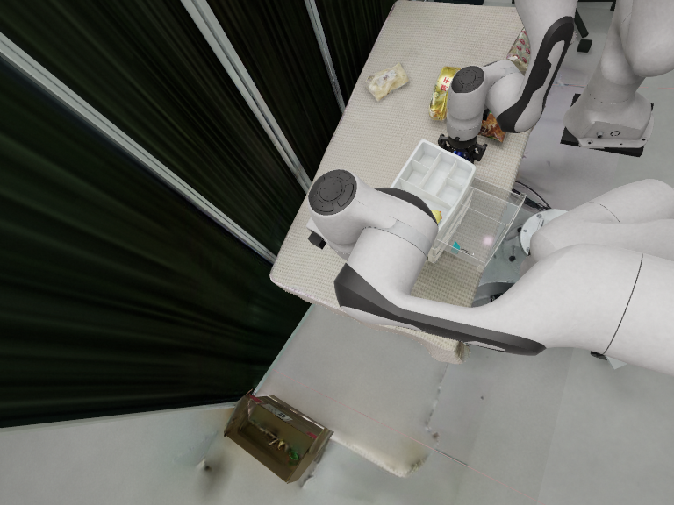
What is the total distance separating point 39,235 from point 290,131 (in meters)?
1.144

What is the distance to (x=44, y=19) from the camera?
553 mm

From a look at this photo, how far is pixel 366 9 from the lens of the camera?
168.2 cm

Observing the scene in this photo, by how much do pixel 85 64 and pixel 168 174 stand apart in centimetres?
23.2

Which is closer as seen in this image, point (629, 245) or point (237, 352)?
point (629, 245)

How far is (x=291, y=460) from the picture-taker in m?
1.536

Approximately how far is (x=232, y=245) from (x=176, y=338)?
311 mm

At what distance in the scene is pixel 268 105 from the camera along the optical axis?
1.412 metres

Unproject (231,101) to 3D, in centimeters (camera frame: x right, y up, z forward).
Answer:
(-33.5, 48.0, 116.8)

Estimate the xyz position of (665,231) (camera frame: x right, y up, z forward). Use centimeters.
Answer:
(46.8, 2.9, 52.5)

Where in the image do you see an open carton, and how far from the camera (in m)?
(255,413), 1.633 m

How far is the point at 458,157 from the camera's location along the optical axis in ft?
2.993

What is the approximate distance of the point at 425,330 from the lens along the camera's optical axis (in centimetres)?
44.4

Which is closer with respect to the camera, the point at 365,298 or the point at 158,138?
the point at 365,298

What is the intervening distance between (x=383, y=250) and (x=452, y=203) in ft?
1.708

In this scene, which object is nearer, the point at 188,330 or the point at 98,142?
the point at 98,142

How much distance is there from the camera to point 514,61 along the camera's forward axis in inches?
46.58

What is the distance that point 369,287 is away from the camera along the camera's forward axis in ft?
1.490
